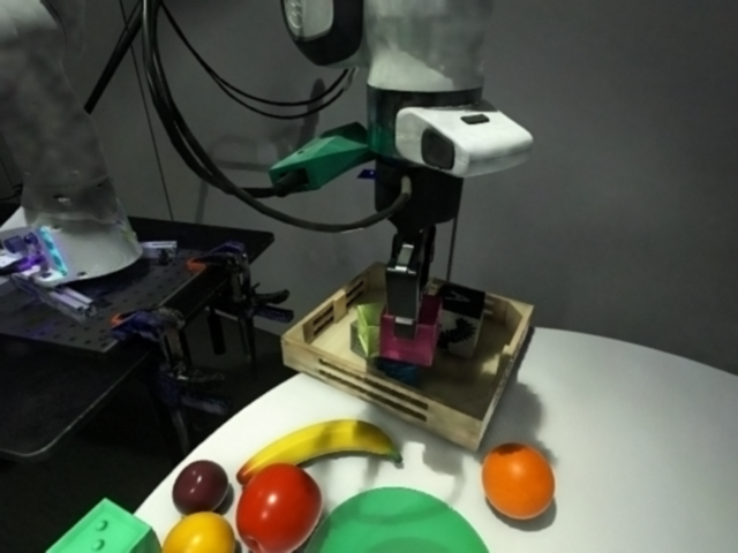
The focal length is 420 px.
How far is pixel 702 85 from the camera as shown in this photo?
88.0 centimetres

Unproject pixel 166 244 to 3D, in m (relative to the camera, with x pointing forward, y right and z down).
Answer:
(0.791, -0.382, -0.060)

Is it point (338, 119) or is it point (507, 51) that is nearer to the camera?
point (507, 51)

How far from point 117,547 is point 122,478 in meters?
1.180

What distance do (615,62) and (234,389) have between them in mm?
1539

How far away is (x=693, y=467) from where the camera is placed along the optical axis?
0.495 metres

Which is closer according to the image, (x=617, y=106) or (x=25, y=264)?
(x=25, y=264)

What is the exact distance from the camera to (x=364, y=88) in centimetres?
120.0

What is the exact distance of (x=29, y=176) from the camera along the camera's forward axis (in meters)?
0.586

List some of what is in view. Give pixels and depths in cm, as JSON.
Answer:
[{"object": "toy orange", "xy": [528, 490], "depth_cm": 40.5}, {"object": "red apple", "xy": [271, 516], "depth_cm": 36.8}, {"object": "dark purple plum", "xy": [208, 492], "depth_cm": 41.6}, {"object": "pink block", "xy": [429, 305], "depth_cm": 42.9}, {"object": "wooden tray", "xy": [460, 398], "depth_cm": 57.6}, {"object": "yellow banana", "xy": [317, 441], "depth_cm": 48.1}]

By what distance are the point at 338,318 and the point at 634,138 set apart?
0.814 metres

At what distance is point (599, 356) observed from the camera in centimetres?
66.6

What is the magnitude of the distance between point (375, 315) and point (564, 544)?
0.320 meters

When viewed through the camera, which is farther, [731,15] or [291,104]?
[731,15]

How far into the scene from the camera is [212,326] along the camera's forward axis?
815 mm

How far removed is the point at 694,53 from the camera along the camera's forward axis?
86.3cm

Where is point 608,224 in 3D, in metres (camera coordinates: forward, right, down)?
(1.077, 0.614, -0.135)

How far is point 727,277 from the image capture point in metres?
1.013
